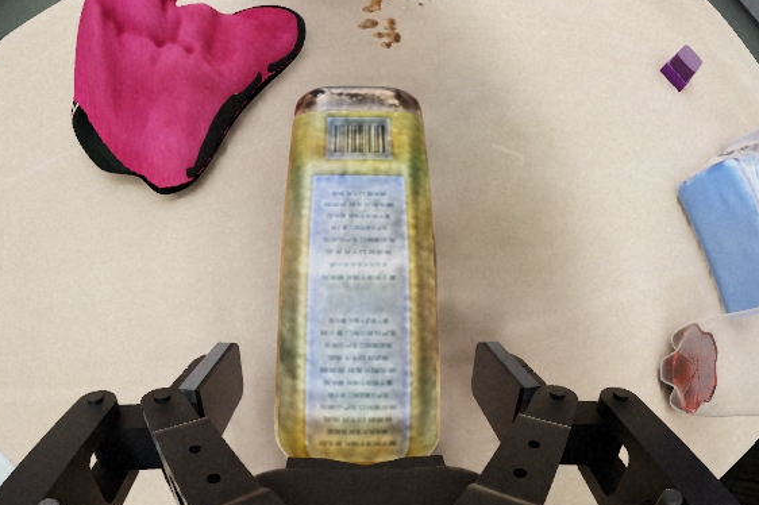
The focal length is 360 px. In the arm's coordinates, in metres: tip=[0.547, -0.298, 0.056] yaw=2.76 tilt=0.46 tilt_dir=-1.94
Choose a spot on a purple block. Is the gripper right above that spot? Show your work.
Purple block: pixel (682, 68)
Where the gripper would land: (356, 362)
Offset right in the picture ≈ 0.336 m
Offset up in the picture ≈ 0.251 m
Picture right, in the arm's axes = (cos(yaw), sin(yaw)) = (cos(2.76), sin(2.76)) = (-0.928, 0.372)
Picture up, in the arm's axes = (-sin(yaw), cos(yaw)) = (-0.372, -0.928)
Move = offset right × picture right + offset up × picture up = 0.336 × (-0.928, 0.372) + 0.251 × (-0.372, -0.928) = (-0.405, -0.108) m
Target = tip + move = (0.547, -0.298) + (-0.405, -0.108) = (0.142, -0.406) m
Length of the move = √((-0.405)² + (-0.108)²) = 0.419 m
Lined up (within 0.02 m)? 0.419 ≥ 0.02, so no
